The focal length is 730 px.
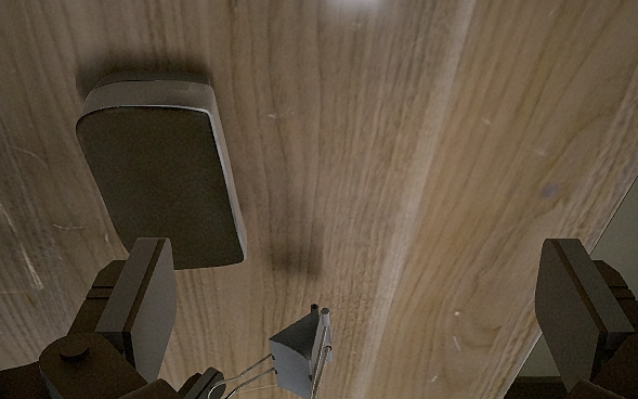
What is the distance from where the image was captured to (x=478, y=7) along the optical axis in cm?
29.3

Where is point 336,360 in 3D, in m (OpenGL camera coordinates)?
(0.012, -0.114, -0.520)

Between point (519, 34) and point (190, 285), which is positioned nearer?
point (519, 34)

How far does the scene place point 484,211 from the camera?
1.291 ft

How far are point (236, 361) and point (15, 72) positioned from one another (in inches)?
10.78

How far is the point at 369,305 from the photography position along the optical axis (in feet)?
1.524

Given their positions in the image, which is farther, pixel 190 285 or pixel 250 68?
pixel 190 285

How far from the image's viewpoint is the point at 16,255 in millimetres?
420

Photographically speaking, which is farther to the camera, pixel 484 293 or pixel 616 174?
pixel 484 293

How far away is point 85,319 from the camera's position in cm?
14.4

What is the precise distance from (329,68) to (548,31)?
0.092 meters

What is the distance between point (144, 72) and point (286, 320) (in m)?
0.217

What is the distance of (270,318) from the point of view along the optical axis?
18.72 inches

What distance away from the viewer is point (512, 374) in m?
0.539

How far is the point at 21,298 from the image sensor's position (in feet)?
1.494

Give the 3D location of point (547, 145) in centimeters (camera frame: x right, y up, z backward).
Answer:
(11.1, 2.6, -35.5)

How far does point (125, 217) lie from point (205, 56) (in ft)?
0.295
